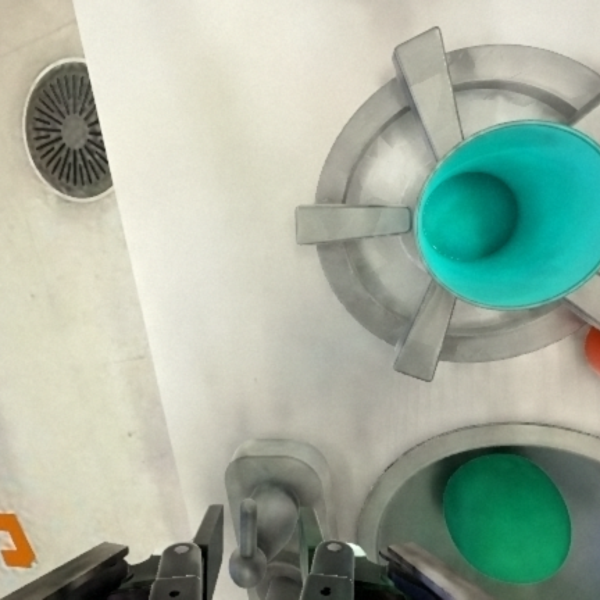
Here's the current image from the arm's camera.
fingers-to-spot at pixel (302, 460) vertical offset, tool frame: up by 1.7 cm
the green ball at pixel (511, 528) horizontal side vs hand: right
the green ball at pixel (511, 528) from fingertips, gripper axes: right by 12.7 cm / down by 1.6 cm / forward by 4.4 cm
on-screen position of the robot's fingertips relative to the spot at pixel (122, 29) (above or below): below
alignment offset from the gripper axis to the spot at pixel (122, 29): left by 7.3 cm / up by 23.8 cm
